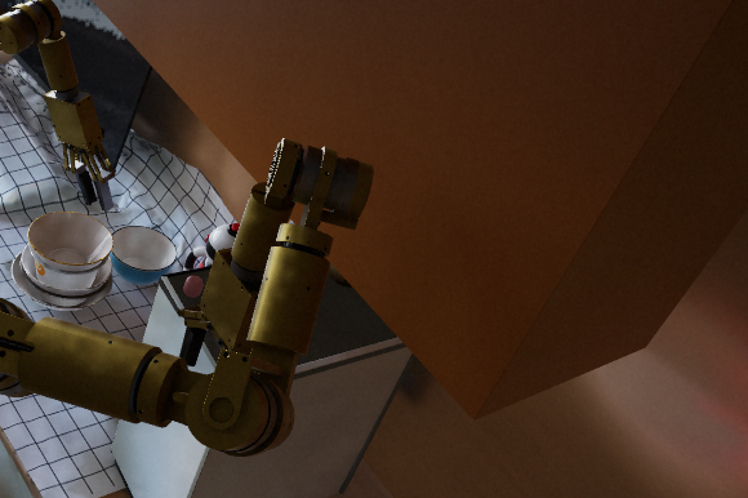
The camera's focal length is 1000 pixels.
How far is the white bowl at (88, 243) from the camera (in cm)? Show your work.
Actual span ≈ 15.3 cm
Edge pixels: (28, 241), (113, 241)
Span in pixels = 113 - 28 = 85 px
Distance = focal length · actual span / span in pixels = 1000 · 15.3 / 85 = 180.0 cm
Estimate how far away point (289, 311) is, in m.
1.04
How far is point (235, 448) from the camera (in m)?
0.93
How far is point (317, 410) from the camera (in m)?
1.49
